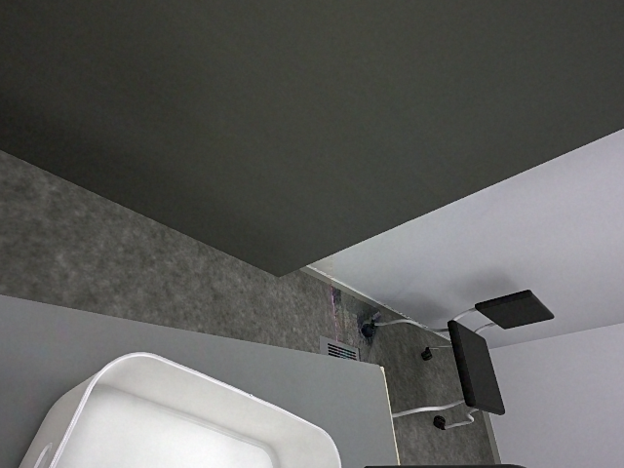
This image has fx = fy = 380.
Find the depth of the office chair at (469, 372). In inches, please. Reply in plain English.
Measured from the camera, the office chair at (469, 372) is 73.4 inches away.

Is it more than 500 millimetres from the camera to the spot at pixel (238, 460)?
no

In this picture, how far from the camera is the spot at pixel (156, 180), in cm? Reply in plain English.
The spot at pixel (156, 180) lies at roughly 118.7 centimetres from the camera.

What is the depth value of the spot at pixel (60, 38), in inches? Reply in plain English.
The range from the camera to the spot at pixel (60, 38) is 31.3 inches.

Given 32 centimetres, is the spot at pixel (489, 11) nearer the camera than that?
no

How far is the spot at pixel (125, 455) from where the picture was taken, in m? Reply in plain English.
The distance between the lens and the spot at pixel (125, 455) is 0.335 metres.

